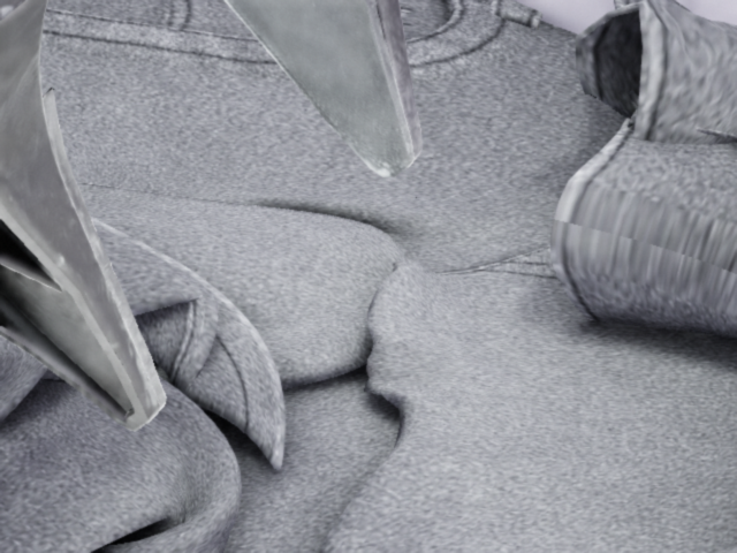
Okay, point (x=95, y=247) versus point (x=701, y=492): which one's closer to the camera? point (x=95, y=247)
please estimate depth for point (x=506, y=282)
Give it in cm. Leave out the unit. 62.1
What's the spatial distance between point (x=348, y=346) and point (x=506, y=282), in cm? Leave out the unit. 5.9
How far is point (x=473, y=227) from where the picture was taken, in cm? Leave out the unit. 63.8
